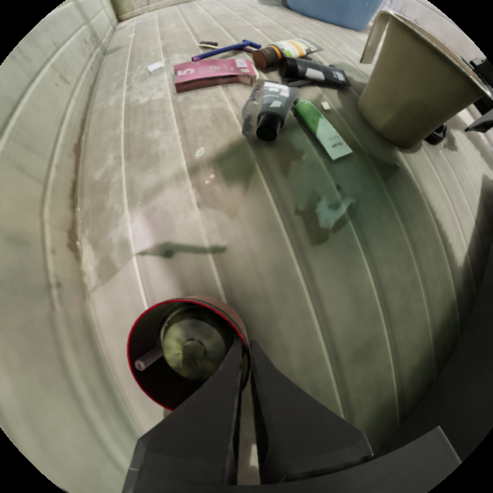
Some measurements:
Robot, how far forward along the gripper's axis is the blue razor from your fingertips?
202 millimeters along the approach axis.
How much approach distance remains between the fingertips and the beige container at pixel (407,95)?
About 85 millimeters, forward only.
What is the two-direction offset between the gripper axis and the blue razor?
Adjust 29 millimeters to the left and 292 millimeters up.
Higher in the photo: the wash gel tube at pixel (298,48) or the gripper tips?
The wash gel tube at pixel (298,48) is higher in the photo.
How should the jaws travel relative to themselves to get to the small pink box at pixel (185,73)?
Estimate: 73 millimeters to the left, 233 millimeters up and 170 millimeters forward.
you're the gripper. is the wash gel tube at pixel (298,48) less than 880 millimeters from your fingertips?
Yes.
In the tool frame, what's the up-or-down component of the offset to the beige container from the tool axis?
Estimate: 191 millimeters up.
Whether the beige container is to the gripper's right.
Yes.
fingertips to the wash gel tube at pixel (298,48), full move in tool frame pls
The hand-frame displacement from the fingertips to the wash gel tube at pixel (298,48) is 78 millimeters to the right, 291 millimeters up and 185 millimeters forward.
